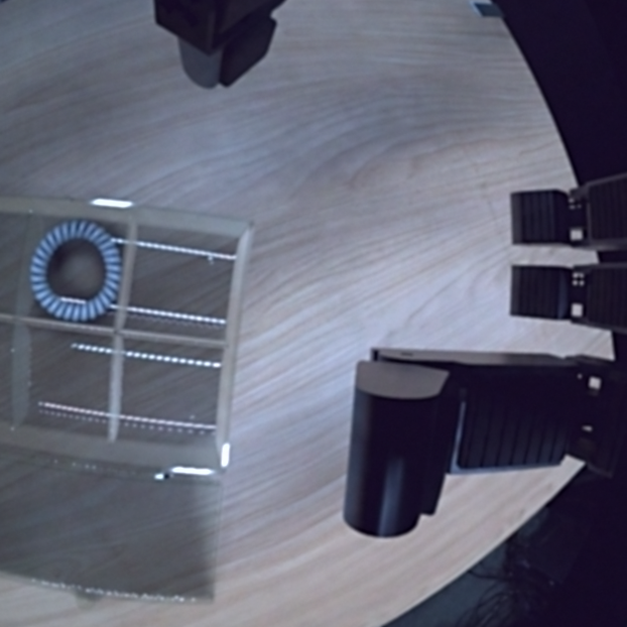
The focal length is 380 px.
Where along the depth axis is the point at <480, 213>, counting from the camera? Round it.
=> 0.27 m.
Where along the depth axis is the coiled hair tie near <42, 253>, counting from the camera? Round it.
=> 0.16 m.
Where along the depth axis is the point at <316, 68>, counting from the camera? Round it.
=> 0.23 m.
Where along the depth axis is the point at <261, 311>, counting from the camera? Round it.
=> 0.22 m.
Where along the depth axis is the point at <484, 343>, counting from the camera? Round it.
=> 0.27 m.
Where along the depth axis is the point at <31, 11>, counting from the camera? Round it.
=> 0.16 m.
